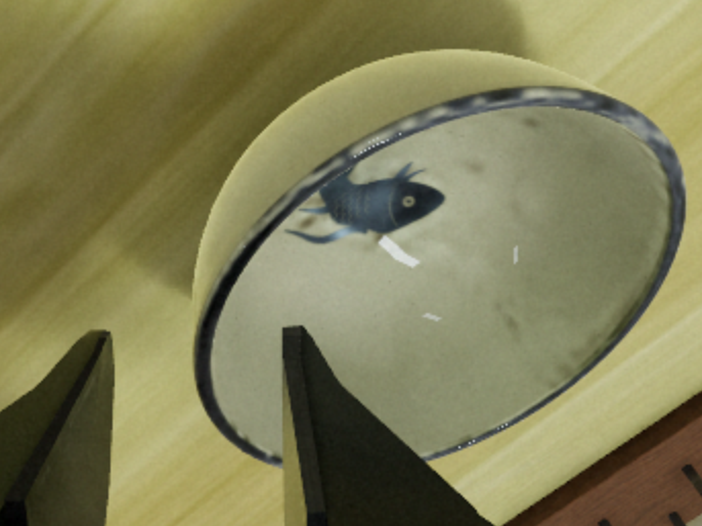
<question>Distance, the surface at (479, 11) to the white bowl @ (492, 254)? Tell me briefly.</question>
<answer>Looks like 6.5cm.</answer>
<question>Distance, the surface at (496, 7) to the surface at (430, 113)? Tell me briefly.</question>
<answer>Looks like 7.9cm.</answer>
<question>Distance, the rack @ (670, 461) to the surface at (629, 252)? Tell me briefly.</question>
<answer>Looks like 23.2cm.</answer>
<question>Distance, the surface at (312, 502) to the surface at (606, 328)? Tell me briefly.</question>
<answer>Looks like 13.0cm.</answer>
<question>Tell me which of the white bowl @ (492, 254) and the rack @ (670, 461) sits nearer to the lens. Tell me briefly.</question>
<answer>The white bowl is in front.</answer>
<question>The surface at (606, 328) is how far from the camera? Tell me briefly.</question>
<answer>Roughly 23.0cm.</answer>
